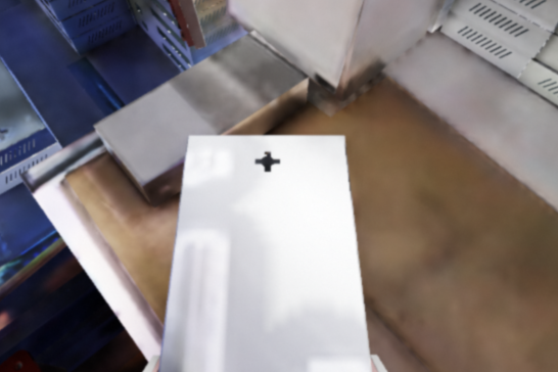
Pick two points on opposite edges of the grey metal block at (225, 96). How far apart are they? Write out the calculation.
Actual size ≈ 17.2 cm
Edge pixels: (121, 168), (286, 56)
Size in the image = sqrt((286 - 121)^2 + (168 - 56)^2) = 199 px
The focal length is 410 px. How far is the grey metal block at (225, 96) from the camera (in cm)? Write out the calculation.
Depth = focal length * actual size / size in the image = 410 * 17.2 / 199 = 35.4 cm
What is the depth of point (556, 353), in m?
0.29
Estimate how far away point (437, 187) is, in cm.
34.9
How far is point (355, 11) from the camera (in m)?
0.30
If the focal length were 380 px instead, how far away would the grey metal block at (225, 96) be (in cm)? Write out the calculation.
Depth = focal length * actual size / size in the image = 380 * 17.2 / 199 = 32.8 cm
